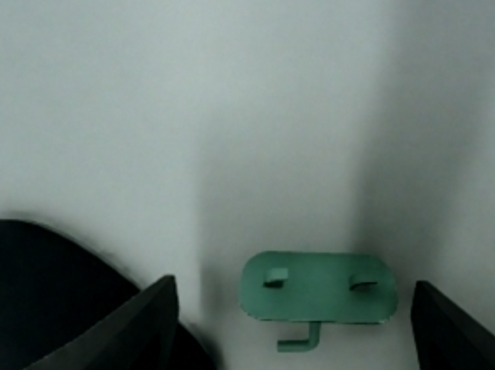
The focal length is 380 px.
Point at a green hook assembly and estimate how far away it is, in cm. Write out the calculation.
Position in the image: (332, 283)
Endpoints: (238, 301), (398, 301)
Size in pixels = 398 - 238 = 160 px
Actual size ≈ 4.6 cm
Distance from the camera = focal length · actual size / size in pixels = 380 · 4.6 / 160 = 10.9 cm
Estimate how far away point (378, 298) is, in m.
0.108
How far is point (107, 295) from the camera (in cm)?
11.6
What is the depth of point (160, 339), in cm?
9.3
